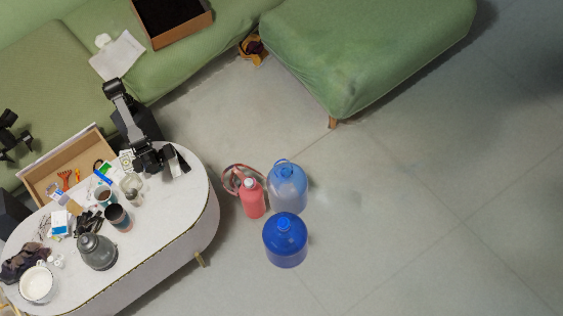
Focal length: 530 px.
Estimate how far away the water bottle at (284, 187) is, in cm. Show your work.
True size: about 18.9 cm
Edges: (267, 187), (308, 187)
Size in the image = 308 - 267 = 41 px
Depth = focal length * true size / size in the image = 530 * 18.9 / 41 = 244.3 cm
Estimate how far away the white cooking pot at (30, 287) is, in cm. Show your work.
True size: about 14.8 cm
Edges: (23, 297), (52, 273)
Size in the image = sqrt((52 - 23)^2 + (297 - 273)^2) = 38 px
Depth = focal length * true size / size in the image = 530 * 14.8 / 38 = 206.4 cm
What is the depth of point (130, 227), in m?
2.224
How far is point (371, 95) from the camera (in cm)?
263.2
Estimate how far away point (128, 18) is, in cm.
281.0
